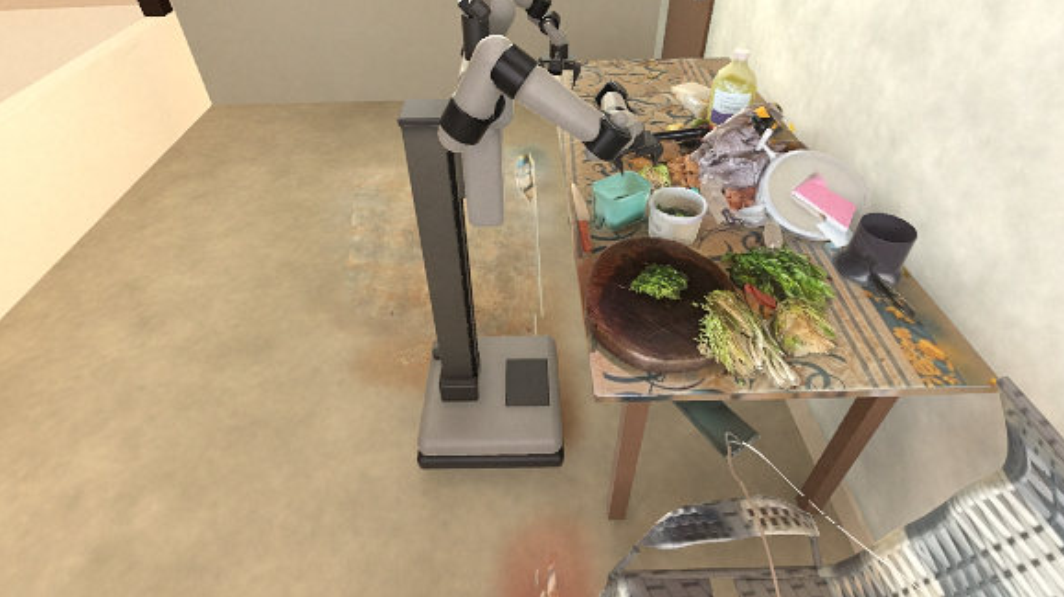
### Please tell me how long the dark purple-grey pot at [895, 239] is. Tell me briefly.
About 0.6 feet, I think.

